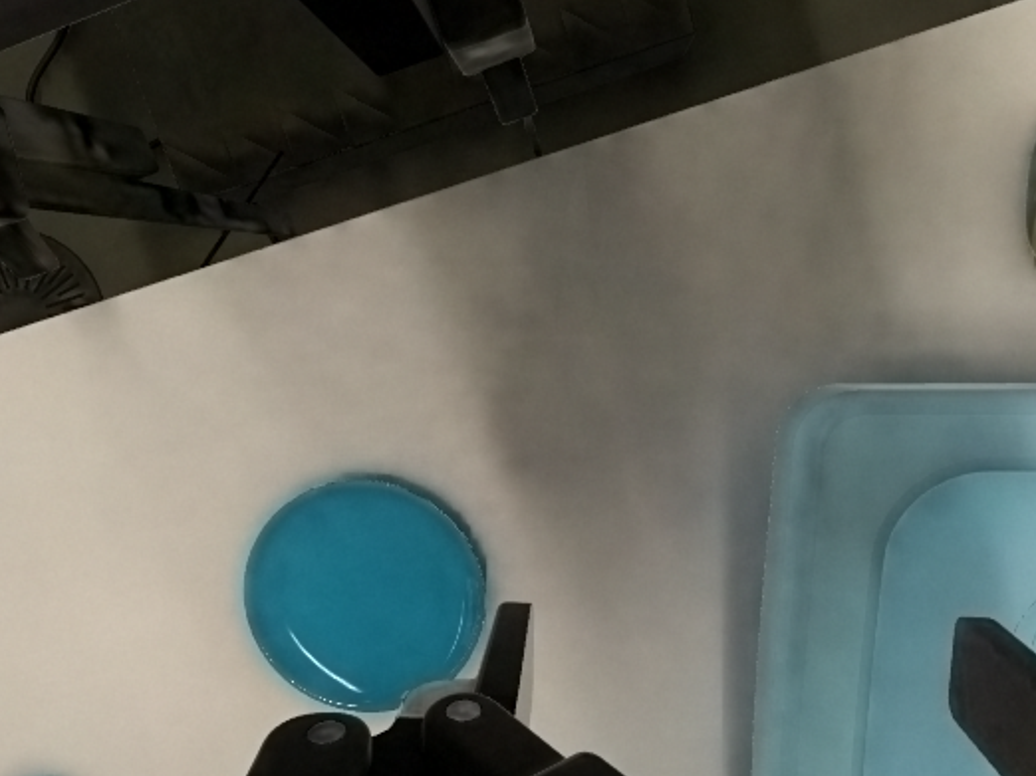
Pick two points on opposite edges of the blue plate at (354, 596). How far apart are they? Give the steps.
Real size ~ 9.8 cm
Edge pixels: (260, 649), (466, 538)
Size in the image = sqrt((466 - 260)**2 + (649 - 538)**2) = 234 px
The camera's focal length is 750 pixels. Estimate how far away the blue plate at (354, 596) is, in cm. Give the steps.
Depth = focal length * real size / size in the image = 750 * 9.8 / 234 = 31.4 cm
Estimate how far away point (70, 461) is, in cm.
30.7
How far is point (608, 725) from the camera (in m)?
0.318
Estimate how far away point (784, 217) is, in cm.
28.6
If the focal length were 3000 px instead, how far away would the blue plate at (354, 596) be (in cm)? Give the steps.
Depth = focal length * real size / size in the image = 3000 * 9.8 / 234 = 125.6 cm
